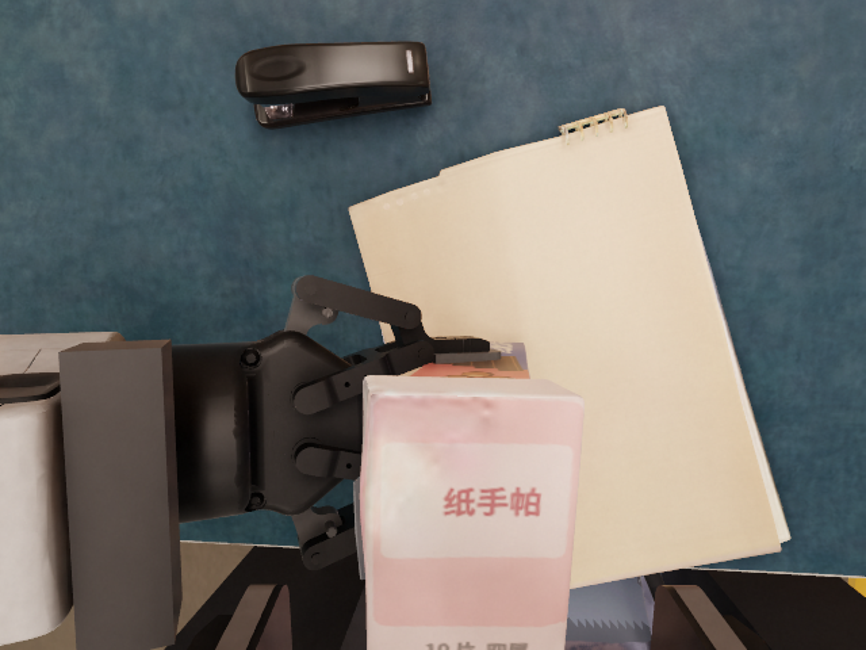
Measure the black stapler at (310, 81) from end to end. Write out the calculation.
Real size: about 11.4 cm
Edge pixels: (239, 92), (427, 64)
Size in pixels = sqrt((427 - 239)^2 + (92 - 64)^2) = 190 px
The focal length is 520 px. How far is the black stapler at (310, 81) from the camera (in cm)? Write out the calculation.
Depth = focal length * real size / size in pixels = 520 * 11.4 / 190 = 31.2 cm
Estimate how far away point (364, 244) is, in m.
0.36
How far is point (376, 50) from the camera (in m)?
0.31
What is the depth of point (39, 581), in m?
0.14
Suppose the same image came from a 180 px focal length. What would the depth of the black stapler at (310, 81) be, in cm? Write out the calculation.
Depth = focal length * real size / size in pixels = 180 * 11.4 / 190 = 10.8 cm
